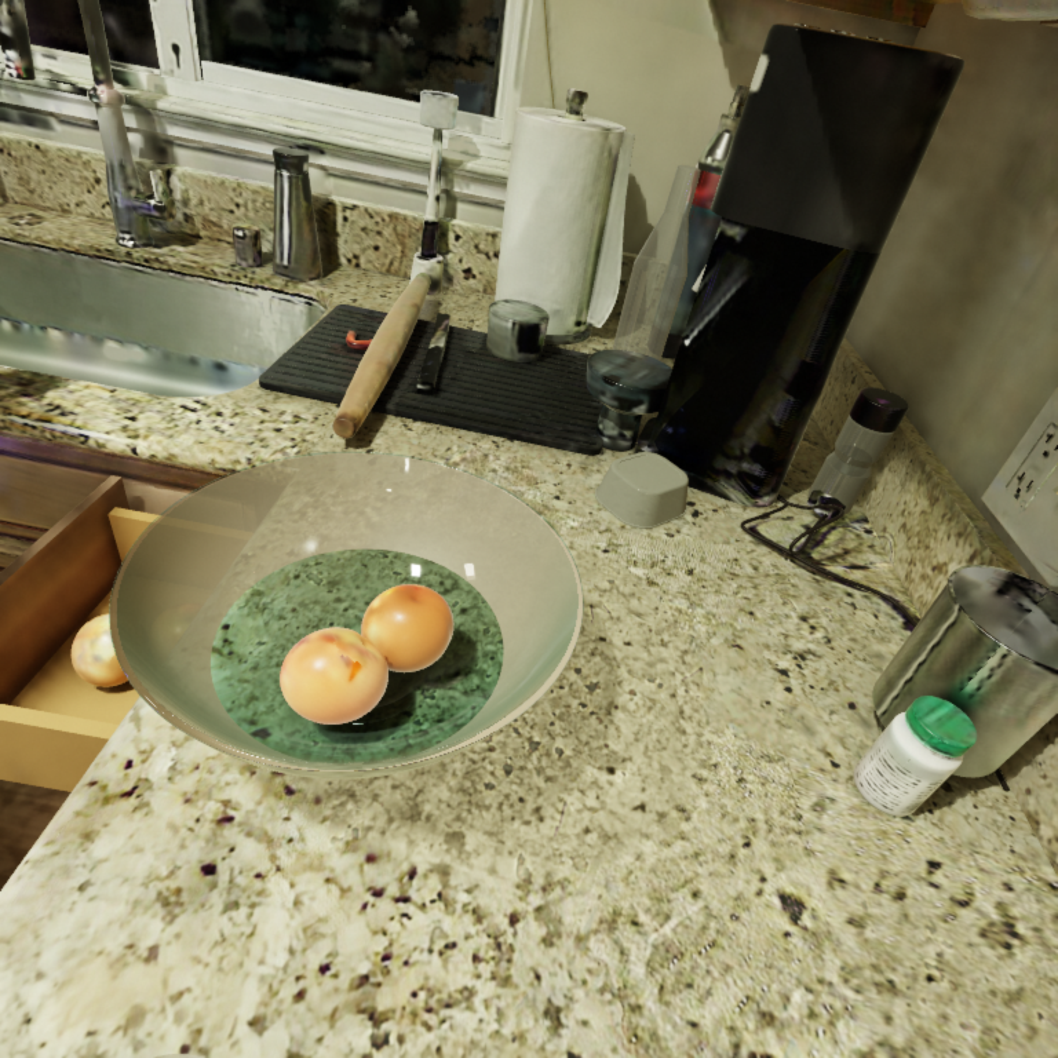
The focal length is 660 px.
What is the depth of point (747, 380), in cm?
68.6
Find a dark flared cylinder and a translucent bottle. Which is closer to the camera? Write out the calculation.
Dark flared cylinder: pixel (619, 374), depth: about 74.9 cm
Translucent bottle: pixel (655, 298), depth: about 92.9 cm
Compare the depths: 74.9 < 92.9
Closer: dark flared cylinder
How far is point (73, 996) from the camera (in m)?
0.32
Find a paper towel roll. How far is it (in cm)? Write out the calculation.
Position in the image: (584, 172)
Edges: (502, 217), (623, 229)
Size in pixels = sqrt((623 - 502)^2 + (229 - 217)^2) = 122 px
True size: about 18.0 cm
Depth = focal length * true size / size in pixels = 660 * 18.0 / 122 = 97.4 cm
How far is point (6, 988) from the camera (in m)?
0.32
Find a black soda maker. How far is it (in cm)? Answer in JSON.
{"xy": [849, 164], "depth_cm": 56.3}
